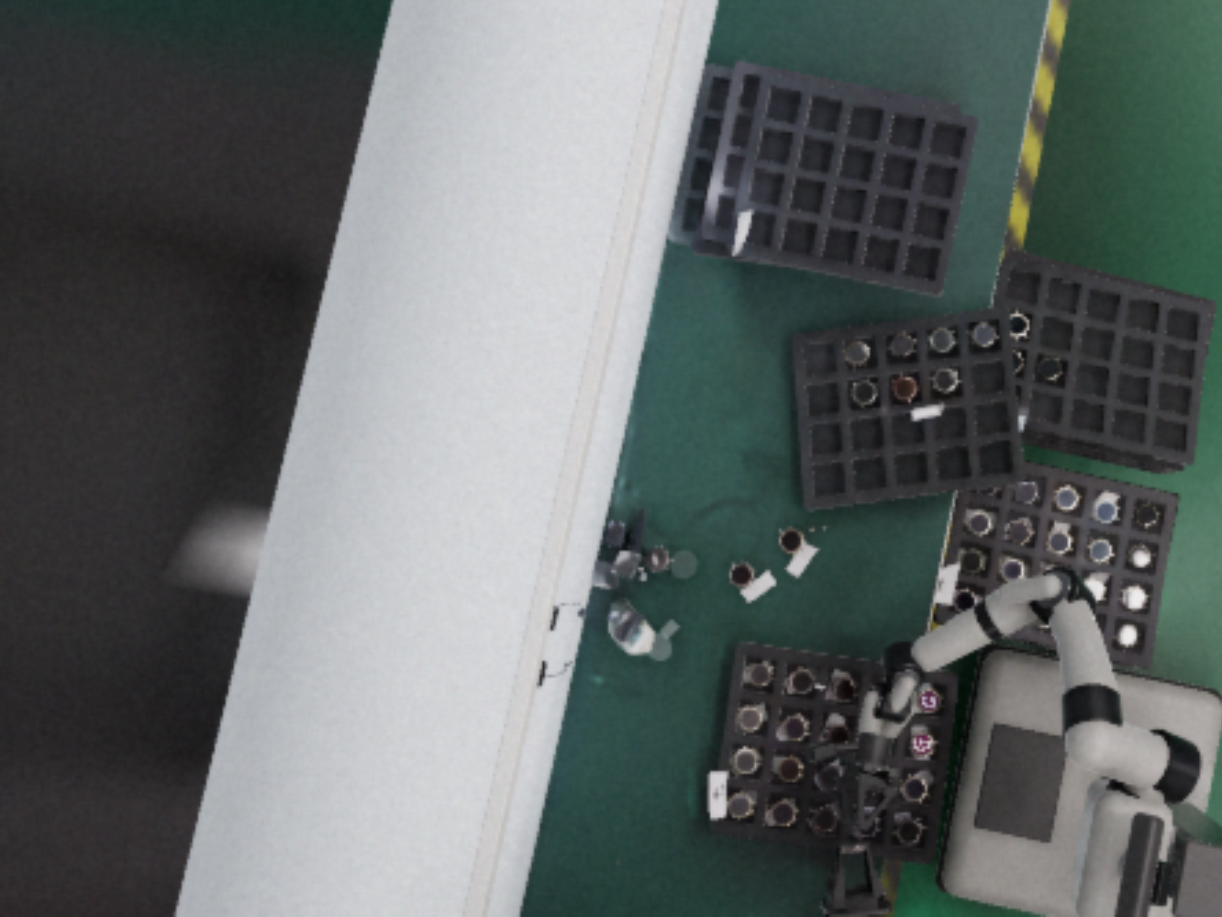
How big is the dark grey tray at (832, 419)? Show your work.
Actual span ≈ 36.9 cm
Edge pixels: (798, 421), (1015, 394)
Apparent span = √((1015 - 798)² + (421 - 394)²) = 219 px
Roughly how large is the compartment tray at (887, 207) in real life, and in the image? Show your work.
Actual span ≈ 36.8 cm
Edge pixels: (743, 162), (960, 207)
Apparent span = √((960 - 743)² + (207 - 162)²) = 222 px
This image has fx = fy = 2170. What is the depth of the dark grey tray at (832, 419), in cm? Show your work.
Depth = focal length × actual span / apparent span = 2170 × 36.9 / 219 = 365.6 cm
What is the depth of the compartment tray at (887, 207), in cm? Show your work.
Depth = focal length × actual span / apparent span = 2170 × 36.8 / 222 = 359.7 cm
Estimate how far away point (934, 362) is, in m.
3.675
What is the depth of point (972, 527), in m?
3.760
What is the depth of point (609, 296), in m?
3.089
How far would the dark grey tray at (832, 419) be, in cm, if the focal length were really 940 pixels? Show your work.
Depth = focal length × actual span / apparent span = 940 × 36.9 / 219 = 158.4 cm
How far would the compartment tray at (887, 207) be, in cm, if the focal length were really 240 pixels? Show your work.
Depth = focal length × actual span / apparent span = 240 × 36.8 / 222 = 39.8 cm
